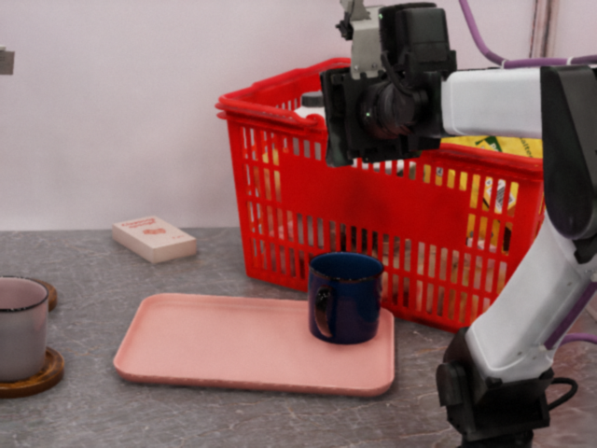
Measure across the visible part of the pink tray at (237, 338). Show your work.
True size ~ 30.9 cm
Edge pixels: (125, 335), (393, 352)
Size in the image = sqrt((393 - 125)**2 + (352 - 335)**2) = 269 px
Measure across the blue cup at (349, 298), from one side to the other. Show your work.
True size ~ 8.5 cm
Edge pixels: (307, 298), (381, 298)
Size in the image = 381 - 307 = 74 px
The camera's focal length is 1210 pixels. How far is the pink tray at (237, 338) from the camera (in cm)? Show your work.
Depth = focal length * true size / size in the image = 1210 * 30.9 / 269 = 139.0 cm
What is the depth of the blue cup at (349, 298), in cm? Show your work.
Depth = focal length * true size / size in the image = 1210 * 8.5 / 74 = 139.0 cm
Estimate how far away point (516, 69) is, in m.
0.977
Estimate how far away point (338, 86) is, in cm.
123.7
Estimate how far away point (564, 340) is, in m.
1.039
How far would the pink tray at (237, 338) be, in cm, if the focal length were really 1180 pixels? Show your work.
Depth = focal length * true size / size in the image = 1180 * 30.9 / 269 = 135.5 cm
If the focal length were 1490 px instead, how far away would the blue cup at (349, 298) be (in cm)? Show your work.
Depth = focal length * true size / size in the image = 1490 * 8.5 / 74 = 171.1 cm
